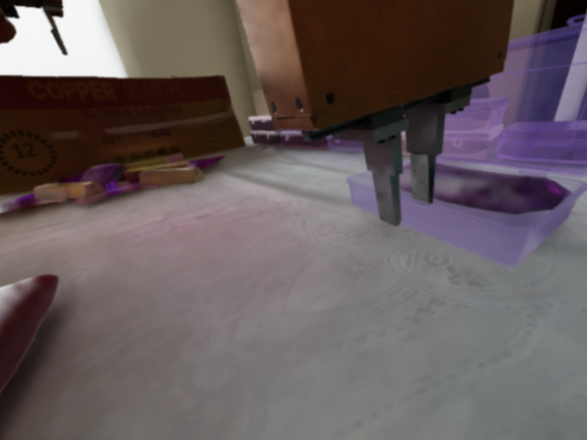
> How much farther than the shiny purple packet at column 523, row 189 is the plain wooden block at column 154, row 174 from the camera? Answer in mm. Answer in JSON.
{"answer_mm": 299}
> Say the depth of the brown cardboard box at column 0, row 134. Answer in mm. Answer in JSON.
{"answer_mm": 484}
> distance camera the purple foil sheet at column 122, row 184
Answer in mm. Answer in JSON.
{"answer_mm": 465}
